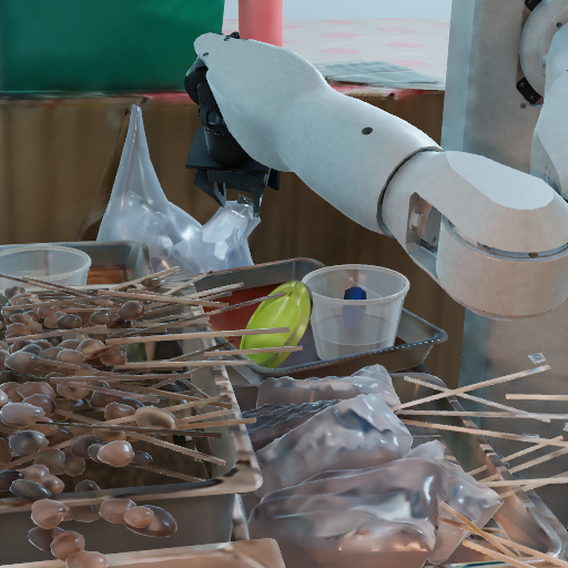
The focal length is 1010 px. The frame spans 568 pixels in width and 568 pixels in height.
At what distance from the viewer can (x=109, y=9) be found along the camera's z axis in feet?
6.01

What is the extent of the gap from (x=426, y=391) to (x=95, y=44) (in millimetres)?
1031

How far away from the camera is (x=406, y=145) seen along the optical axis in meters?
0.91

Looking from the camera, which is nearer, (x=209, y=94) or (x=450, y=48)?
(x=209, y=94)

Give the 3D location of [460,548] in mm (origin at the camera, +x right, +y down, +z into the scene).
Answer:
(159, 238, 906)

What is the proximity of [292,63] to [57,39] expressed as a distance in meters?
0.93

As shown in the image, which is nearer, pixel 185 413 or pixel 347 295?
pixel 185 413

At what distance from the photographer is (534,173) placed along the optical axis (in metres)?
1.00

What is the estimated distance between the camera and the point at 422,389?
45.72 inches

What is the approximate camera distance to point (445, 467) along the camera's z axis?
3.117 feet

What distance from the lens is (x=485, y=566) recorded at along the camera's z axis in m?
0.82

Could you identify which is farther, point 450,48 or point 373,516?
point 450,48

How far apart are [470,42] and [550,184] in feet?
1.49

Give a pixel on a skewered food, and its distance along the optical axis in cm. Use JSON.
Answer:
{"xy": [19, 363], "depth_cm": 89.9}

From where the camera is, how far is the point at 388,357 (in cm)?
124.2

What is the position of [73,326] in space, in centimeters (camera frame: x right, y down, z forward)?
(-22.0, 4.5, 105.3)

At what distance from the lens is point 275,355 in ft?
3.93

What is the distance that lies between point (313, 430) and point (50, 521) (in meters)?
0.31
